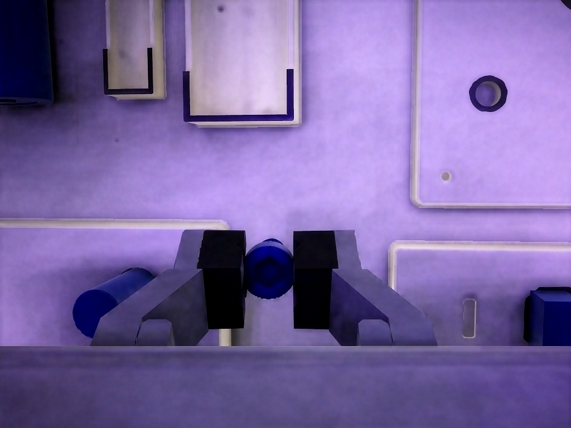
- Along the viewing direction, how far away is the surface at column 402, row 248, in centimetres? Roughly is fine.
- Looks like 22 centimetres.
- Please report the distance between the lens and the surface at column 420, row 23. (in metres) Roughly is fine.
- I'd say 0.21 metres.
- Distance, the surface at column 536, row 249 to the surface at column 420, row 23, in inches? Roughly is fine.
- The distance is about 4 inches.
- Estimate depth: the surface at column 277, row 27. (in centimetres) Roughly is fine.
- The depth is 22 centimetres.
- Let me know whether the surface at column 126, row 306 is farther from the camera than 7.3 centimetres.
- Yes.
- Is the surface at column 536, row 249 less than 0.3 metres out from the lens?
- Yes.
